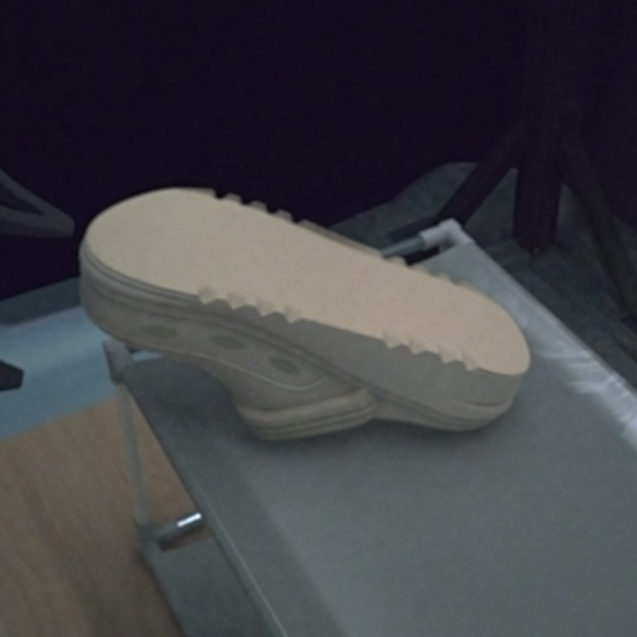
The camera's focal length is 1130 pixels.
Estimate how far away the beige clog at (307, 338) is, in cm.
63.1
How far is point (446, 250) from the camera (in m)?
0.85
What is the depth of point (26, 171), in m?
1.84
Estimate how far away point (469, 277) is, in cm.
80.0
